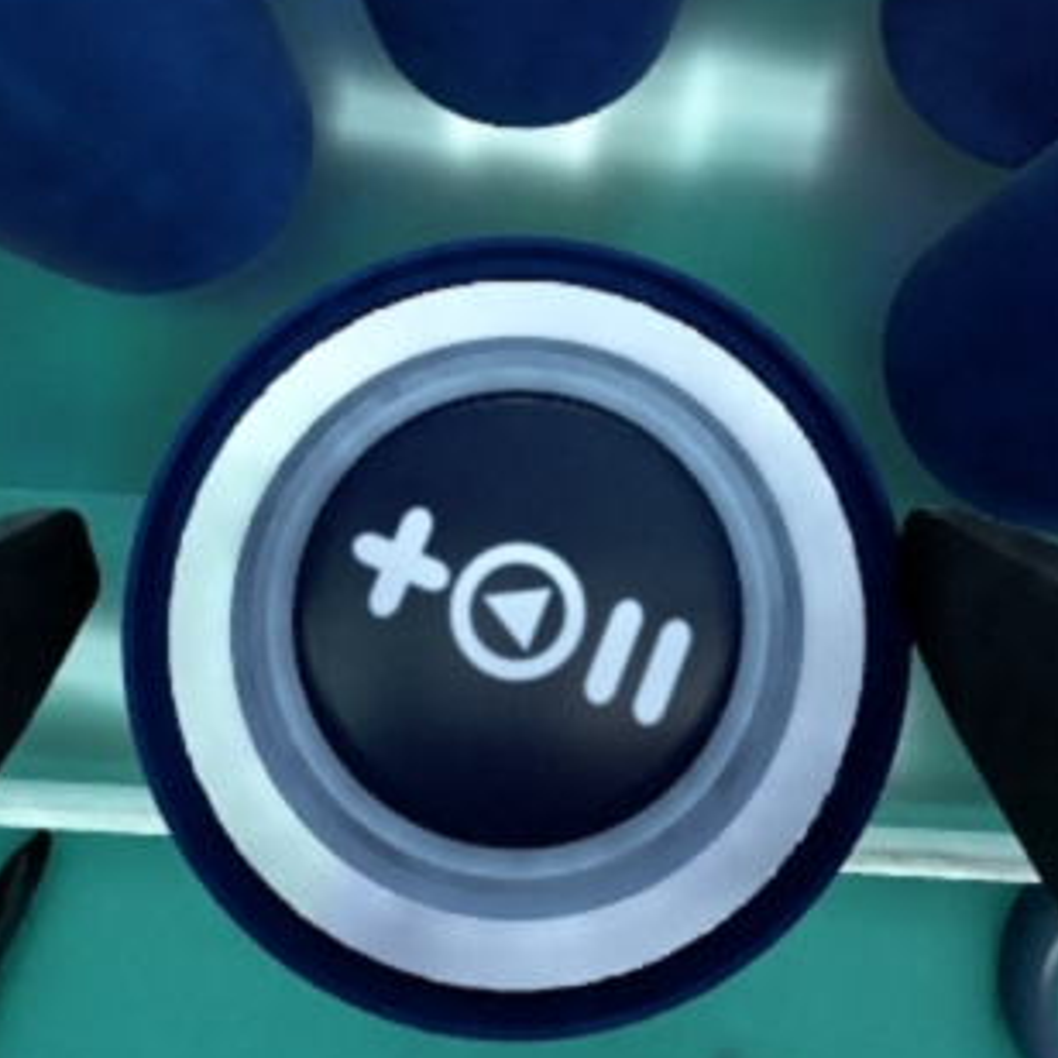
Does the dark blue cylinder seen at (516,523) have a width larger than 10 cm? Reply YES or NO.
NO
